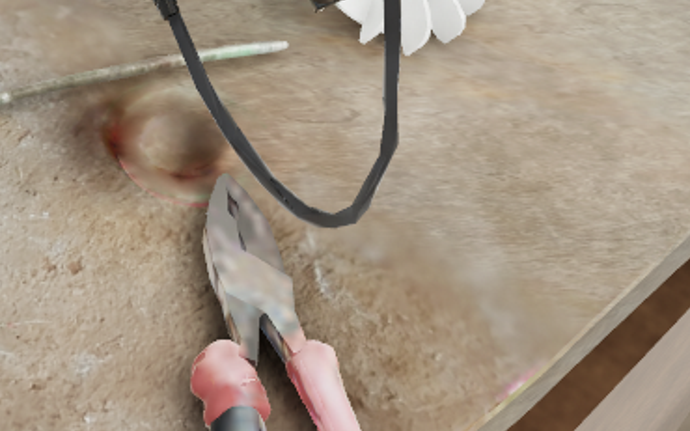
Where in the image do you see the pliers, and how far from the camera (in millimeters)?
(260,284), 485 millimeters

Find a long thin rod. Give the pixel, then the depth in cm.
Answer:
(28, 92), 53.6 cm

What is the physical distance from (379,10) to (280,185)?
17.9cm

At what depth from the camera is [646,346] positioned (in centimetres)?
55.8

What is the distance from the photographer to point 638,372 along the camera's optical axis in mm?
575

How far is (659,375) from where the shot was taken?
2.151 feet

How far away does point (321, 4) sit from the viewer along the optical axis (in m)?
0.454

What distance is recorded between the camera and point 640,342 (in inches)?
21.99

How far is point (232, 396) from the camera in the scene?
44.7 centimetres

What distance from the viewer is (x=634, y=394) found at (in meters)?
0.621

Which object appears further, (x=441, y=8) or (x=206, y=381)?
(x=441, y=8)

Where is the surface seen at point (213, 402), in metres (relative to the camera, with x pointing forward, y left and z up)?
(0.449, 0.043, -0.061)

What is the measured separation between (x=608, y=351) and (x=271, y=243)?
151mm

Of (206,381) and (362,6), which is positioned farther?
(362,6)

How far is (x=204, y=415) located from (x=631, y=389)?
0.222m

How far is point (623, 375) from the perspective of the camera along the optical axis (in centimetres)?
54.6

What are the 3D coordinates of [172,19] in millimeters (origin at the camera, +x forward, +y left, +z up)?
(440, 56, 63)
